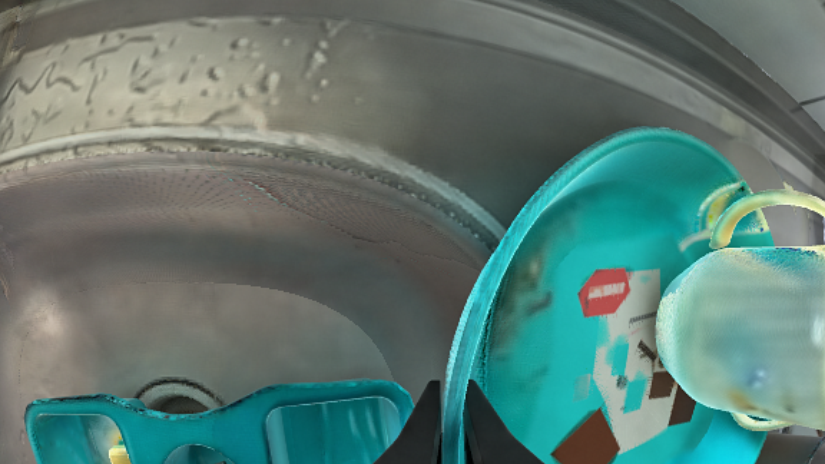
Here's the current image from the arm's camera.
Determine the lateral and vertical displacement of the end effector required to align it with the yellow baby sippy cup at pixel (724, 353) in the end effector's frame. I need it in cm.
10.0 centimetres to the right, 0.4 centimetres up

Please tell me the depth of the yellow baby sippy cup at pixel (724, 353) as seen from the camera. I need it in cm.
11.4 centimetres

